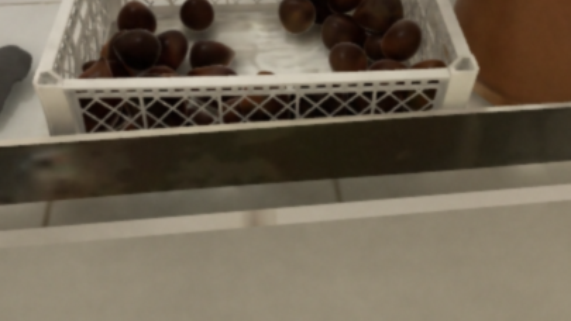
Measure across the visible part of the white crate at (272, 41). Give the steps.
Real span ≈ 41.9 cm
Endpoints: (50, 32), (451, 5)
Apparent span = √((451 - 50)² + (32 - 5)²) = 402 px
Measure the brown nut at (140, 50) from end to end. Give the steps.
Real span ≈ 5.0 cm
Endpoints: (123, 33), (154, 64)
Apparent span = √((154 - 123)² + (64 - 33)²) = 44 px
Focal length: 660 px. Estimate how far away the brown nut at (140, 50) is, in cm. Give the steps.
Depth = focal length · real span / apparent span = 660 · 5.0 / 44 = 75.0 cm
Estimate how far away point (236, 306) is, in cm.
59.5
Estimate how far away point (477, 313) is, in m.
0.592
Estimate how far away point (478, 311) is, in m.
0.593
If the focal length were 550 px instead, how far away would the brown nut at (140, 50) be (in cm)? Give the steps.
Depth = focal length · real span / apparent span = 550 · 5.0 / 44 = 62.5 cm
